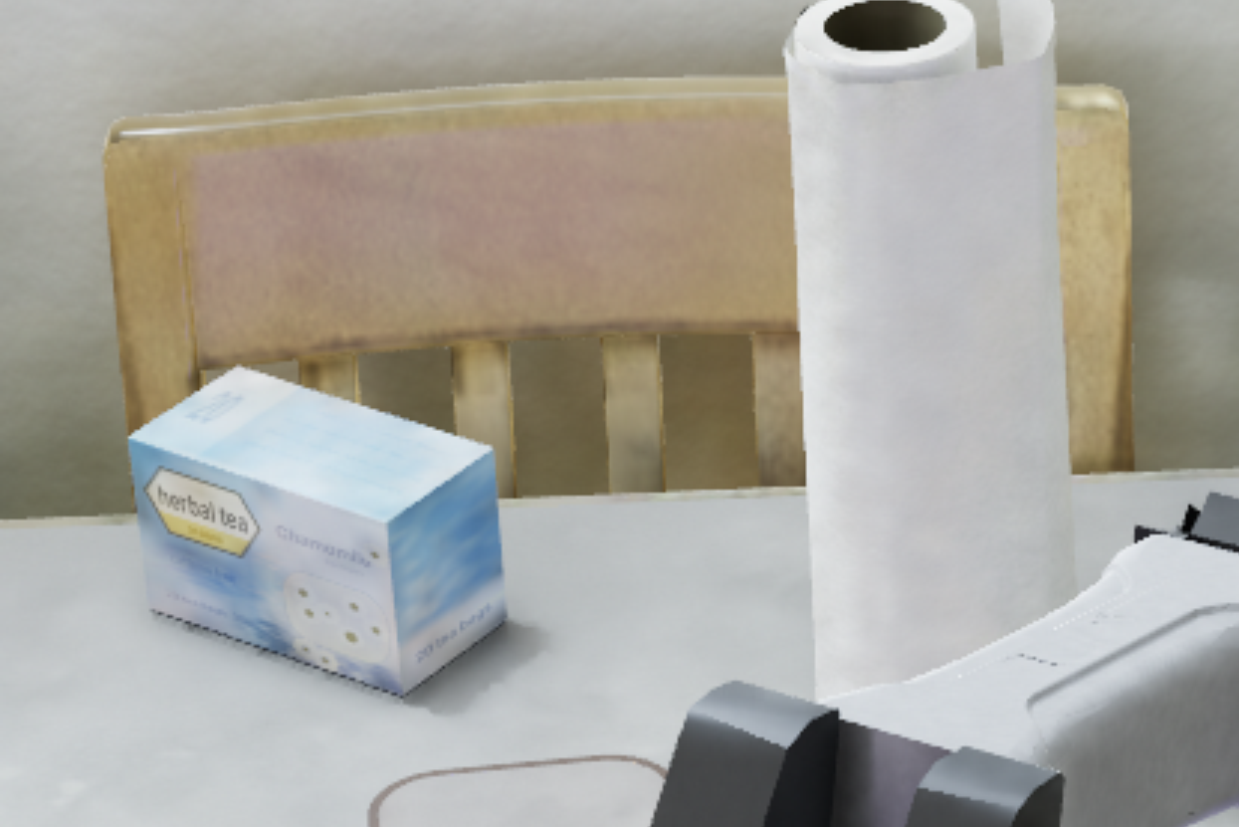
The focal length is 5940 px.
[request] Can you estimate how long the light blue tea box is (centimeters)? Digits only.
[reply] 15
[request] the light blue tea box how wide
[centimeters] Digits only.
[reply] 10
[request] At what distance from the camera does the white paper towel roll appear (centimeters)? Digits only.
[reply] 220
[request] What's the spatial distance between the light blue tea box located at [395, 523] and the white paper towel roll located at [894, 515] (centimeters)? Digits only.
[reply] 20
